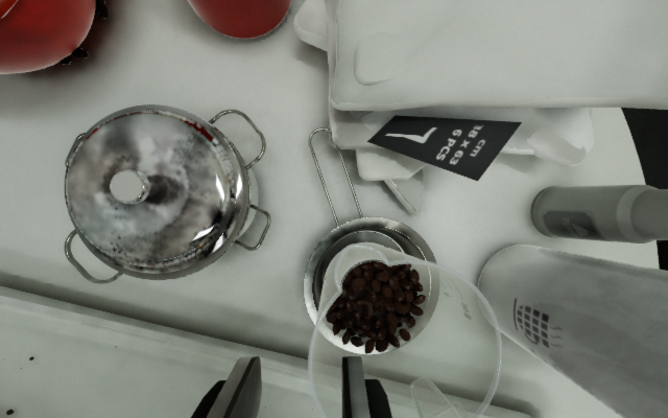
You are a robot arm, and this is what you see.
Hey, is the round metal kitchenware seen at <179, 193> within 8 inches of your fingertips right now? True or false? -> True.
does point <623, 6> fall within 6.4 inches of gripper tips
True or false? -> False.
Which way to point <3, 353> from the tool tip, left or right? Tell me briefly. -> Hmm, left.
Question for the scene: gripper goes 2 inches ahead in its facing direction — is point <282, 178> still beyond it? True or false? -> True.
Relative to the gripper, how far over to the left or right is point <282, 178>? Answer in a sentence. -> I'd say 1.2 inches left.
